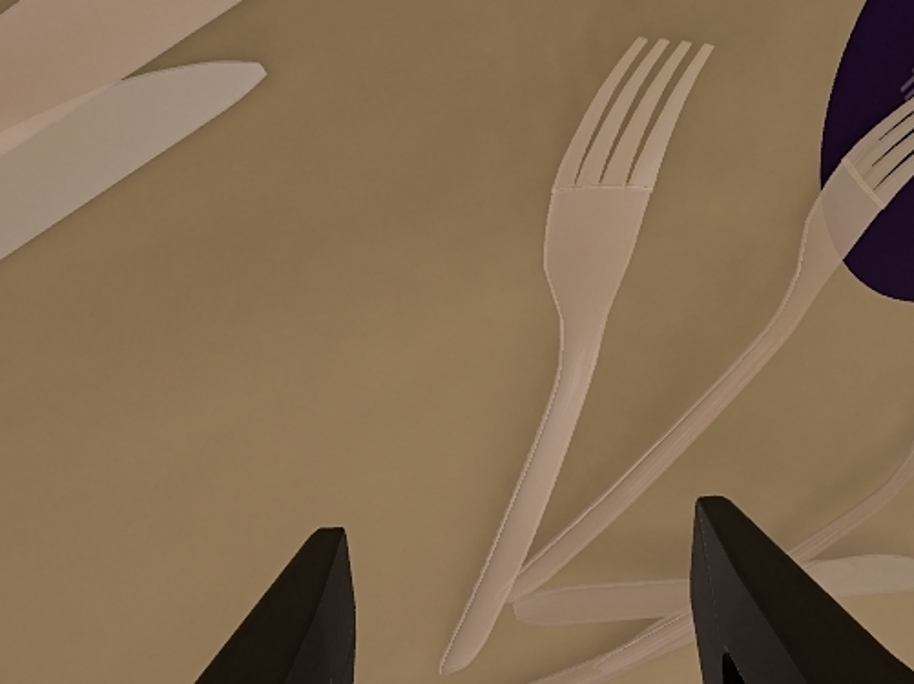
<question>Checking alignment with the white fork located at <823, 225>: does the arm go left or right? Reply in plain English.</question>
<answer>It's right for the white fork located at <823, 225>.</answer>
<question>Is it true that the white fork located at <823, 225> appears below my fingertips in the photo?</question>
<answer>No.</answer>
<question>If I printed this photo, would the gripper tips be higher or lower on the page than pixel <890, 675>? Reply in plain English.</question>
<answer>In the photo, the gripper tips appear higher than pixel <890, 675>.</answer>
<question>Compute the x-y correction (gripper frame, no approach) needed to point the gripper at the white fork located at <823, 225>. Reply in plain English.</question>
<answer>Move 6.9 centimeters right and 2.2 centimeters down.</answer>
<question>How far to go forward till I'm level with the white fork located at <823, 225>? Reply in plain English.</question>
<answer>Looks like 11.3 centimeters.</answer>
